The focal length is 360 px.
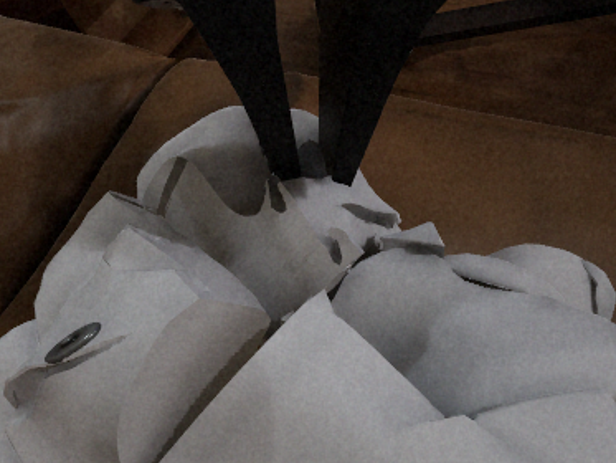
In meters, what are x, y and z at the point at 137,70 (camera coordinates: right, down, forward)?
(-0.186, -0.174, 0.344)

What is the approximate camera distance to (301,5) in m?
1.04

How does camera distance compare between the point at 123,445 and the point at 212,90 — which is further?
the point at 212,90

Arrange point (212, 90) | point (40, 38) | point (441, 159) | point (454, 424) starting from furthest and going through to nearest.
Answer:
point (40, 38) > point (212, 90) > point (441, 159) > point (454, 424)

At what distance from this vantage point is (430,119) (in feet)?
0.97

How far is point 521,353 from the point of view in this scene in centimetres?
8.1

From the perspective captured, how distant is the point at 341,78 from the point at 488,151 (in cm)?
21.3

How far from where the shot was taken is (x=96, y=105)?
325mm

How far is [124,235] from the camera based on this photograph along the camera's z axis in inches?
3.05

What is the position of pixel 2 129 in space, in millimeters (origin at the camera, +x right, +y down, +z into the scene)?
(-317, -104, 309)

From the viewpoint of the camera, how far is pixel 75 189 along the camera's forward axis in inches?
12.23

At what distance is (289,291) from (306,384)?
0.04 metres

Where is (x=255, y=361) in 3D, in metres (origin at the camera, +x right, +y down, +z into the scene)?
(-0.012, 0.025, 0.076)

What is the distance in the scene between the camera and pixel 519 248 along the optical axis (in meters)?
0.17

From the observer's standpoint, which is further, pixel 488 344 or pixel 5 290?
pixel 5 290

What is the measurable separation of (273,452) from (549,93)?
39.75 inches

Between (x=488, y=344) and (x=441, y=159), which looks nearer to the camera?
(x=488, y=344)

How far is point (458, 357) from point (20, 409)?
0.320 feet

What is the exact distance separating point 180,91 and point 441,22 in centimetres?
77.4

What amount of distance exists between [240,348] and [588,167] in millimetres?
270

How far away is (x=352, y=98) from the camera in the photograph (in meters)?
0.10

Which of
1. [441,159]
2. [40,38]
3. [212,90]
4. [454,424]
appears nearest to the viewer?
[454,424]

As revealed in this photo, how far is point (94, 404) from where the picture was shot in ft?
0.21
